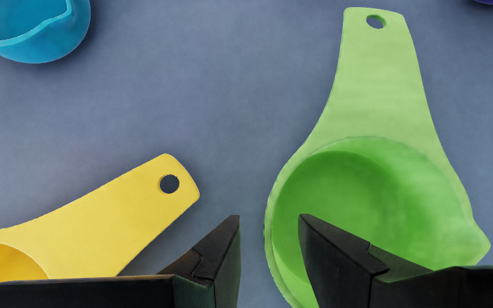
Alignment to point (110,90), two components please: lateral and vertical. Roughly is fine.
Left: 9 centimeters and up: 5 centimeters.

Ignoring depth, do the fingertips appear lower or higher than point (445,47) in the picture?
Lower.

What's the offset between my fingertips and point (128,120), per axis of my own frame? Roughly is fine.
Left: 8 centimeters, up: 4 centimeters and forward: 6 centimeters.

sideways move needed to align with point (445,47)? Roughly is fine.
Right: 11 centimeters.

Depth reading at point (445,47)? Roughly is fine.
16 centimeters.

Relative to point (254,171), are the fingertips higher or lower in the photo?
Lower.

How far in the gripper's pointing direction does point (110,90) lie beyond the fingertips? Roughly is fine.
6 centimeters.

